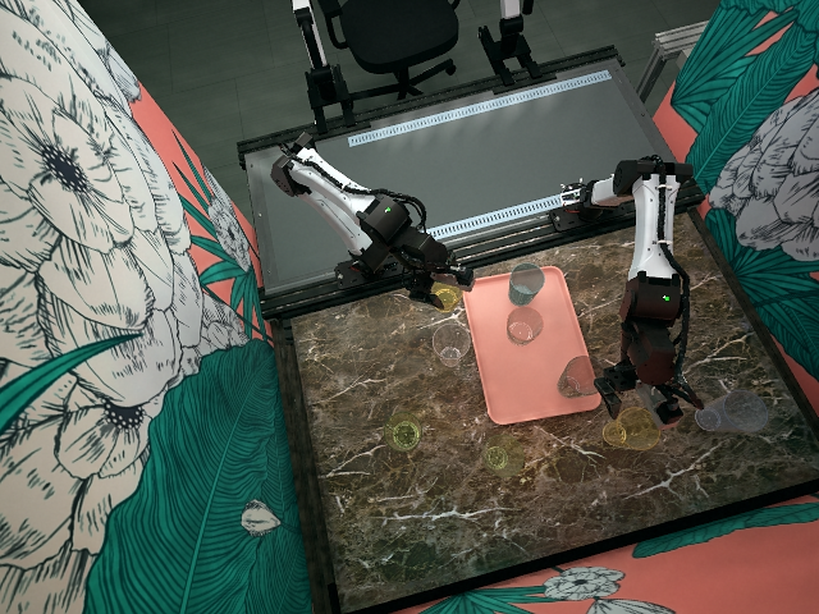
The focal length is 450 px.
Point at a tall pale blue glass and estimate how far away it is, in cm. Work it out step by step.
Location: (745, 408)
Edge pixels: (731, 391), (731, 432)
Apparent size = 432 - 391 = 41 px
Physical size ~ 8.4 cm
Depth = focal length * physical size / apparent size = 450 * 8.4 / 41 = 92.2 cm
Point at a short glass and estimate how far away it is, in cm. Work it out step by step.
Location: (522, 317)
Edge pixels: (525, 306), (525, 345)
Apparent size = 345 - 306 = 39 px
Physical size ~ 9.3 cm
Depth = focal length * physical size / apparent size = 450 * 9.3 / 39 = 107.3 cm
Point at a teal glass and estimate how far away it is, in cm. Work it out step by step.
Location: (524, 284)
Edge pixels: (509, 298), (539, 267)
Apparent size = sqrt((539 - 509)**2 + (298 - 267)**2) = 43 px
Physical size ~ 10.7 cm
Depth = focal length * physical size / apparent size = 450 * 10.7 / 43 = 112.0 cm
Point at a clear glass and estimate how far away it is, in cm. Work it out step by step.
Location: (453, 337)
Edge pixels: (443, 324), (460, 360)
Apparent size = sqrt((460 - 443)**2 + (360 - 324)**2) = 40 px
Physical size ~ 9.1 cm
Depth = focal length * physical size / apparent size = 450 * 9.1 / 40 = 102.4 cm
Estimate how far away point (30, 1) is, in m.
0.586
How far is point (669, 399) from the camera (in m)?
0.711
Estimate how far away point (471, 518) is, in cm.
99.1
